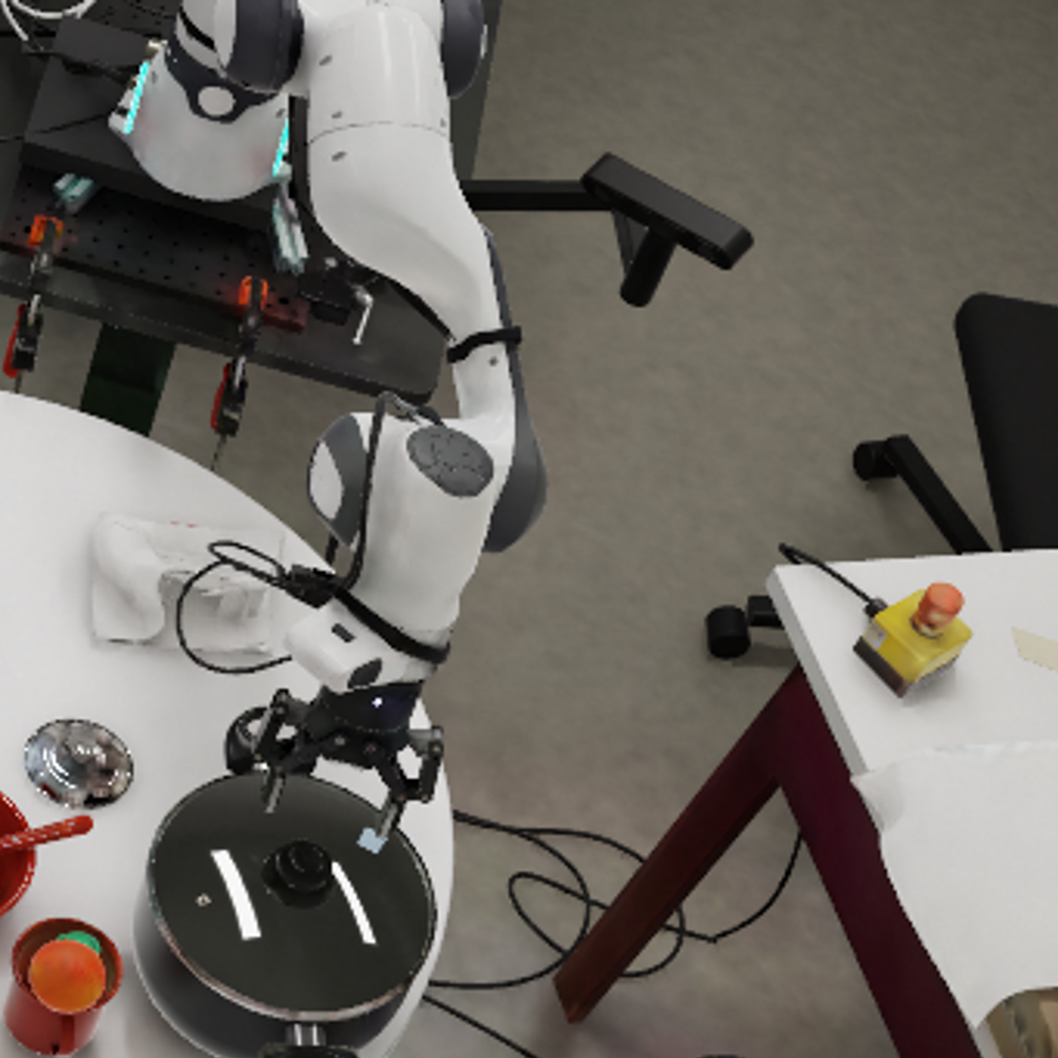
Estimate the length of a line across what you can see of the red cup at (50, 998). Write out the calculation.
True size ≈ 11.2 cm
Edge pixels: (25, 1048), (87, 925)
Size in pixels = sqrt((87 - 25)^2 + (1048 - 925)^2) = 138 px
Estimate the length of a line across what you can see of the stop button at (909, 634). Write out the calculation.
True size ≈ 11.4 cm
Edge pixels: (872, 672), (955, 589)
Size in pixels = sqrt((955 - 872)^2 + (672 - 589)^2) = 117 px
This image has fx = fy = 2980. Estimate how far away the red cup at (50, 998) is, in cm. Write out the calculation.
Distance from the camera = focal length * true size / size in pixels = 2980 * 11.2 / 138 = 241.9 cm
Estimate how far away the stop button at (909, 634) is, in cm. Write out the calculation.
Distance from the camera = focal length * true size / size in pixels = 2980 * 11.4 / 117 = 290.4 cm
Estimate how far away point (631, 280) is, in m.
2.752
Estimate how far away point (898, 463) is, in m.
4.075
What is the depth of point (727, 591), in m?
3.973
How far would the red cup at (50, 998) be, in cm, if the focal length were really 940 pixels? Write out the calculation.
Distance from the camera = focal length * true size / size in pixels = 940 * 11.2 / 138 = 76.3 cm
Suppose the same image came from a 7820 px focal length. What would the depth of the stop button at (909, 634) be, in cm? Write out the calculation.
Distance from the camera = focal length * true size / size in pixels = 7820 * 11.4 / 117 = 761.9 cm
